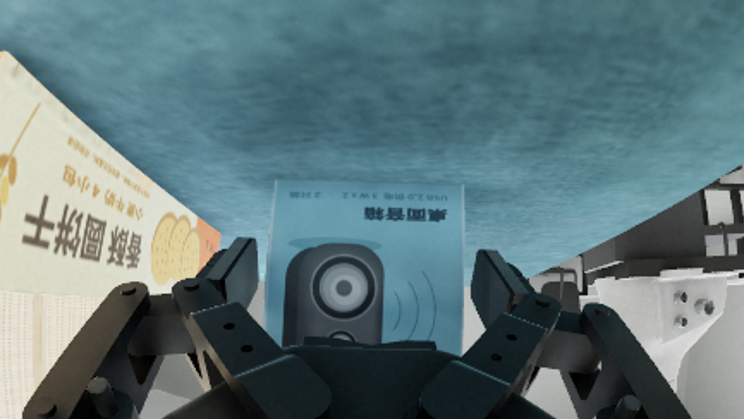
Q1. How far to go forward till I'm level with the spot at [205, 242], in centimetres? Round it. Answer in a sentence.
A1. In the pointing direction, the distance still to close between the jaws and the spot at [205, 242] is 7 centimetres.

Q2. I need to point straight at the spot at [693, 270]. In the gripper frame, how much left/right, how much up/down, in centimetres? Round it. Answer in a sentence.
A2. To line the gripper up with the spot at [693, 270] in its own frame, it should move 39 centimetres right and 10 centimetres down.

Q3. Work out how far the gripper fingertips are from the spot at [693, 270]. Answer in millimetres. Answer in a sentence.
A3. The spot at [693, 270] lies roughly 431 millimetres from the fingertips.

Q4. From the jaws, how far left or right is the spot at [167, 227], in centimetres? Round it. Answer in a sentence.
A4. Measured sideways from the fingers, the position of the spot at [167, 227] is 9 centimetres left.

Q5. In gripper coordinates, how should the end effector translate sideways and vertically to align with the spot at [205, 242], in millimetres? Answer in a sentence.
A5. To center the spot at [205, 242] on the tool axis, the gripper moves 101 millimetres left and 23 millimetres down.

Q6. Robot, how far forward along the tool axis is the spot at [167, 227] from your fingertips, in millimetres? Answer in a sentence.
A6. Measured along the approach axis, the fingertips are short of the spot at [167, 227] by 14 millimetres.

